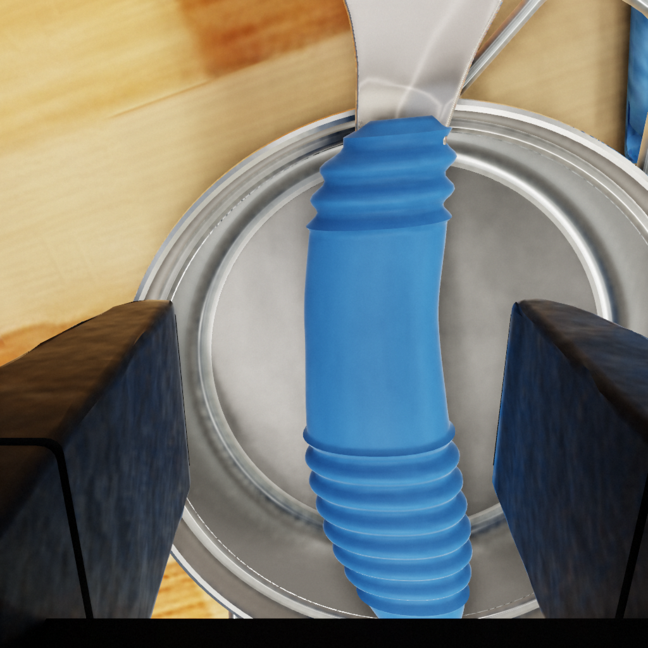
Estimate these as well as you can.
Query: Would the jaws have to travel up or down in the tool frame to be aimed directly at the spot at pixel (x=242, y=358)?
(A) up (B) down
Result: B
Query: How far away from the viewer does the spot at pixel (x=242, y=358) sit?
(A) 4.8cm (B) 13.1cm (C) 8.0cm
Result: B
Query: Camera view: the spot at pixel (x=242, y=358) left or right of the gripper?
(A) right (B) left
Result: B
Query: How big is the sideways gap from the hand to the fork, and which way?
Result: Right by 0.3cm.
